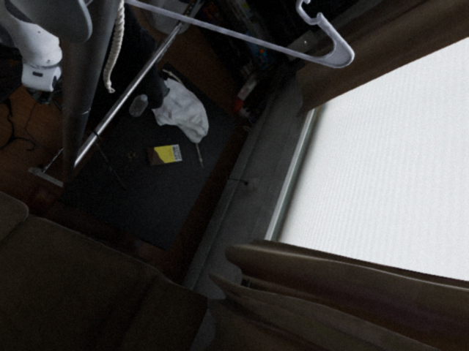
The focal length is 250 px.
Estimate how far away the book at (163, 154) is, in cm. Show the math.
Physical size ≈ 17.3 cm
Edge pixels: (148, 157), (180, 152)
Apparent size = sqrt((180 - 148)^2 + (157 - 152)^2) = 32 px
Distance = focal length * physical size / apparent size = 250 * 17.3 / 32 = 135.2 cm
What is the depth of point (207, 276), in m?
1.62
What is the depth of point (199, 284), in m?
1.64
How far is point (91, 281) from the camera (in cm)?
106.7
